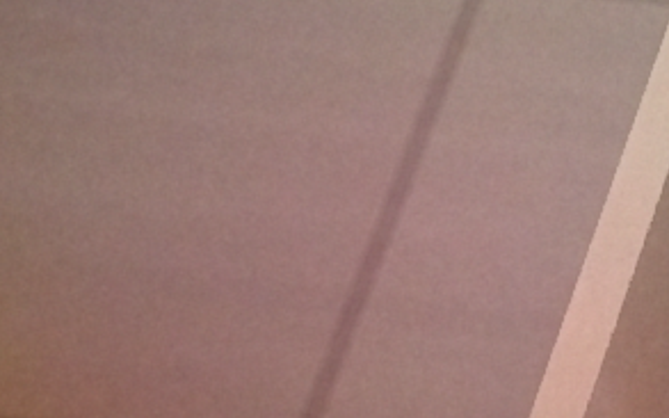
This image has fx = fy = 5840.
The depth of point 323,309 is 9 ft.
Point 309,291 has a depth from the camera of 9 ft.
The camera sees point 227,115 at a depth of 9 ft.
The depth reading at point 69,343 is 9 ft.
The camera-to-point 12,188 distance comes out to 9 ft.
